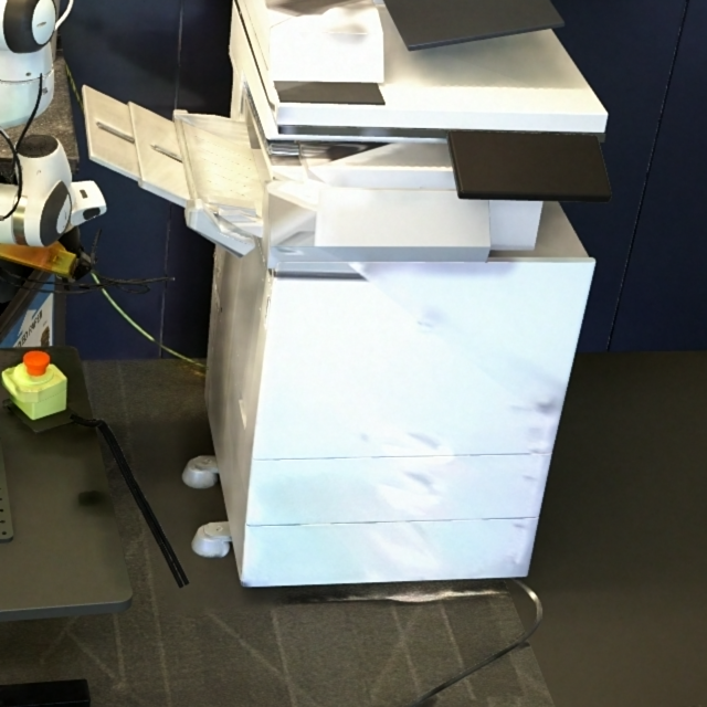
> Does the camera see the spot at (378, 66) at a greater distance than the spot at (187, 561)?
no
> Quick one: depth of the spot at (433, 681)?
around 3.40 m
> For this image, is the spot at (194, 23) less than 7 m away from the camera?
yes
